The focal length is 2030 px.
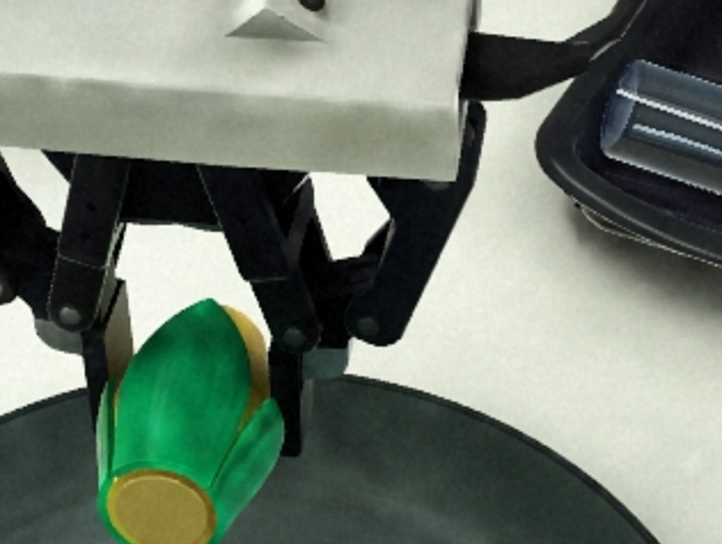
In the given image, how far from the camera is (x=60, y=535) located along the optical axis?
579 mm

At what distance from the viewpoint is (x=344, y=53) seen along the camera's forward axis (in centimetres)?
33.0

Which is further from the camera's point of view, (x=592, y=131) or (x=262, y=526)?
(x=592, y=131)

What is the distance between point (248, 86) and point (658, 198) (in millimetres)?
401

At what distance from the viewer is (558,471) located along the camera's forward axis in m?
0.563

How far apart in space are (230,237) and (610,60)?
303 millimetres

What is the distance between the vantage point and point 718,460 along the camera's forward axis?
24.26 inches

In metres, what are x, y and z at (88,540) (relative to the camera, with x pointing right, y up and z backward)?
(-0.078, -0.077, -0.579)

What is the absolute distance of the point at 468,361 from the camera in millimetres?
649

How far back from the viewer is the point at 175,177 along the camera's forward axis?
1.503ft

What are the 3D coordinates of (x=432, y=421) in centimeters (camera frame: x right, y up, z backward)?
(2.0, -4.3, -58.2)

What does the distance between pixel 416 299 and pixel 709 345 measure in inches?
8.47

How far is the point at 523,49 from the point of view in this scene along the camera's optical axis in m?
0.337

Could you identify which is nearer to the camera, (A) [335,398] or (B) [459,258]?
(A) [335,398]

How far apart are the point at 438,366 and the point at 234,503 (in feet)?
0.583

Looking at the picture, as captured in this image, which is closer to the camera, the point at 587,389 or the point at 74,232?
the point at 74,232

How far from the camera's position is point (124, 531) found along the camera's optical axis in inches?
18.94

